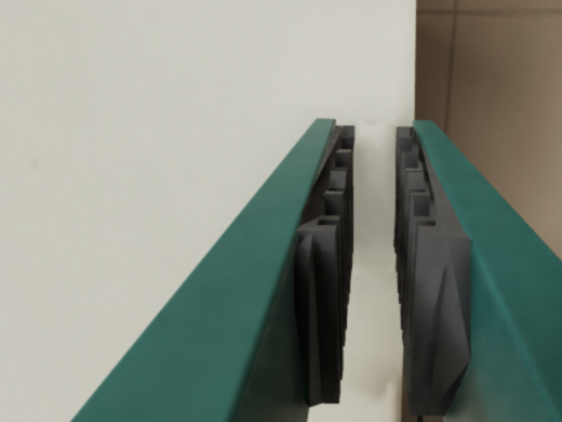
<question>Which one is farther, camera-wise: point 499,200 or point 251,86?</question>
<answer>Point 251,86</answer>
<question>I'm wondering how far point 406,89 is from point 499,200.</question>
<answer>Approx. 4.9 cm</answer>
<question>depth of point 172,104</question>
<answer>Approx. 10.5 cm</answer>
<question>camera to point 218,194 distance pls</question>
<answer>Approx. 10.5 cm</answer>
